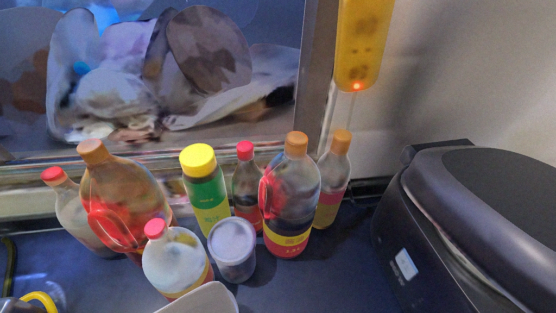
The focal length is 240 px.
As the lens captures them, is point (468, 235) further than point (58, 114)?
No

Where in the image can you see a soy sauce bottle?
[279,207]

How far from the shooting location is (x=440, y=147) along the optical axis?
42.8 centimetres

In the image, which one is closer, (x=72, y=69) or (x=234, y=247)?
(x=234, y=247)

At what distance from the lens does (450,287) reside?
12.08 inches

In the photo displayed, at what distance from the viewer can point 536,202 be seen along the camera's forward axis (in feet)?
0.992

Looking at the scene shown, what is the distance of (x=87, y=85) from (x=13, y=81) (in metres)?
0.172

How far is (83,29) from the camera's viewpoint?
0.630 meters

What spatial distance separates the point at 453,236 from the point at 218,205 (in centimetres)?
35.2

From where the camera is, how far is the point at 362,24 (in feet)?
0.982

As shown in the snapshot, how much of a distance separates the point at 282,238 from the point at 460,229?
10.18 inches

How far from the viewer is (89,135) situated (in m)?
0.566

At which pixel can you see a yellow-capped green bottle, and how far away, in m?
[202,195], 0.391 m

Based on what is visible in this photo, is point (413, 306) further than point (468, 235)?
Yes

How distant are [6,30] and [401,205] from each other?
0.989m

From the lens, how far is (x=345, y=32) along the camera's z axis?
11.94 inches

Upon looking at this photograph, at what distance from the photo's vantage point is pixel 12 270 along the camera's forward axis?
45.3cm

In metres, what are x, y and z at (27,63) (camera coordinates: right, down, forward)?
(-0.616, -0.229, 0.589)

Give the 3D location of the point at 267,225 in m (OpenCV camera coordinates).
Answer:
(-0.019, 0.124, 0.427)
